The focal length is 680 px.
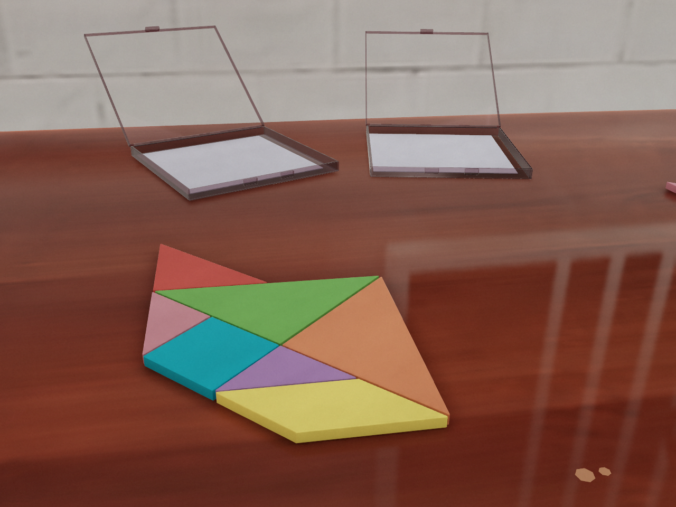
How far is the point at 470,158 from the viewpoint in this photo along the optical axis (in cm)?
52.1

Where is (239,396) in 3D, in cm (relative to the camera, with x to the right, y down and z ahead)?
(-3.5, 5.1, 24.6)

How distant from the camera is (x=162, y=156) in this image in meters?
0.515

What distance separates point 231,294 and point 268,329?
0.036 m

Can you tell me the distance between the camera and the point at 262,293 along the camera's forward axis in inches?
12.43

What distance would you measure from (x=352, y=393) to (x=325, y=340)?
3.7 centimetres

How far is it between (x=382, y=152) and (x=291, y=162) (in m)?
0.075

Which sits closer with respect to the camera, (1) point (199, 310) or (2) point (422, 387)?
(2) point (422, 387)

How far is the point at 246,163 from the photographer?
0.501 metres

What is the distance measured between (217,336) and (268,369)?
33 millimetres

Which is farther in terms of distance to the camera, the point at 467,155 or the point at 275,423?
the point at 467,155

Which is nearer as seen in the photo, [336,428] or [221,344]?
[336,428]

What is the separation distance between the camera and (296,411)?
0.239 m

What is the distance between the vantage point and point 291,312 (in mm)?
300

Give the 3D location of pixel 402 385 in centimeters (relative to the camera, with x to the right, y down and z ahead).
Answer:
(2.4, 4.9, 25.3)

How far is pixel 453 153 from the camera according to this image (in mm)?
533

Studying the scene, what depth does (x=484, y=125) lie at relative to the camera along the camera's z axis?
58.3cm
